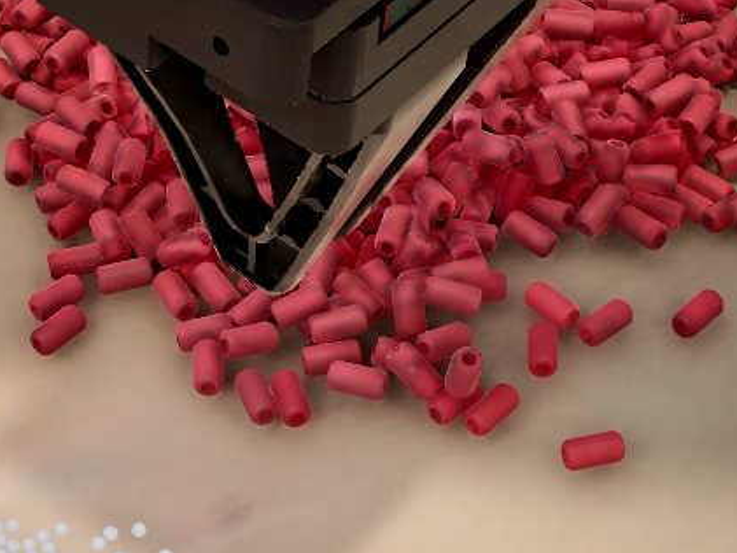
Work out how far the red cylinder located at (123, 174) is from the camera's viewpoint. Use cm. Just the number. Answer: 37.6
What depth does the camera see the spot at (403, 130) at in cm? Just the number. Answer: 25.3
Could you work out the distance between the spot at (405, 107) and the spot at (403, 130) in cm? Just the number. Answer: 1.2
Please compute the straight-line distance between the red cylinder located at (123, 174) and the spot at (554, 525). Use cm. Just the number. Answer: 11.4
How much distance separates the camera from the spot at (405, 107) in cm? Just the number. Answer: 24.1
Compare the spot at (655, 214) with the spot at (167, 32): which one is closer to the camera? Answer: spot at (167, 32)
In this picture, how far from the camera is the spot at (554, 525) in cm? Just the number. Answer: 32.5
